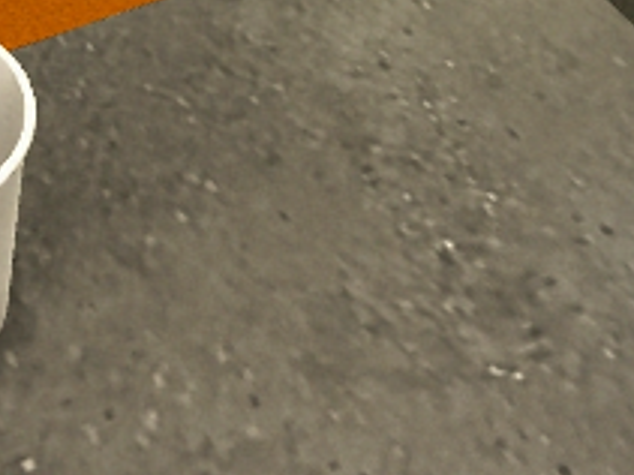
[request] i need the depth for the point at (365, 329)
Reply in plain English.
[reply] The depth is 44.2 cm.
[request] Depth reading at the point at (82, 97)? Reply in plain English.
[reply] Roughly 48.9 cm.
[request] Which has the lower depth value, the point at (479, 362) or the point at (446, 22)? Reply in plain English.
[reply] The point at (479, 362) is nearer.
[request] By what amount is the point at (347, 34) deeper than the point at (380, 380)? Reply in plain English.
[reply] 9.8 cm behind.
